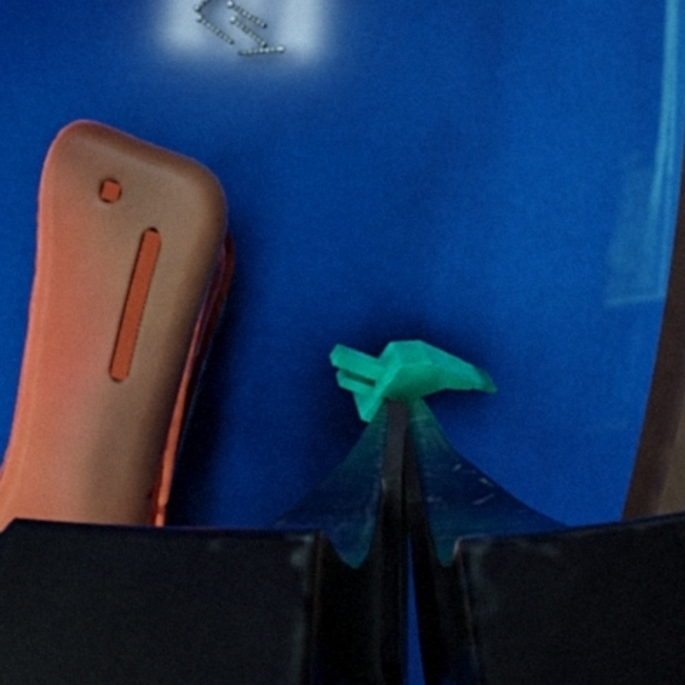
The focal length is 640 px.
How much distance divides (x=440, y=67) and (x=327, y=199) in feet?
0.136

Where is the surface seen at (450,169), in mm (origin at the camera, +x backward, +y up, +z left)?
(-147, 41, -26)

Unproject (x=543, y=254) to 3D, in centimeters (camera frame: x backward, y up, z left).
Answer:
(-15.4, 2.2, -5.0)

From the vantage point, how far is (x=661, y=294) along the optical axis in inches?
6.29

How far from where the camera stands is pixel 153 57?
0.136m

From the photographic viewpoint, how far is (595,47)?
0.142m

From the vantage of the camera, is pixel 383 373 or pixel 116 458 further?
pixel 383 373

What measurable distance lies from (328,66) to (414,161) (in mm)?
30

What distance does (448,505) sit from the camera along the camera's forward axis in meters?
0.082

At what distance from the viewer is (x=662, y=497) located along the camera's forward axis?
0.613 feet

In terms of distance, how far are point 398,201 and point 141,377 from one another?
0.074 m

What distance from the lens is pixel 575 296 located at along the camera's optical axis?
6.21 inches

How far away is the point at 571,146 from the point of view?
14.8cm

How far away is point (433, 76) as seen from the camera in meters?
0.141

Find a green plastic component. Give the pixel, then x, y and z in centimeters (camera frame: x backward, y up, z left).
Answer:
[406,376], at (-14.4, -0.8, -1.4)

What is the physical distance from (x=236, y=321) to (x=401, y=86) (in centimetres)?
6.8
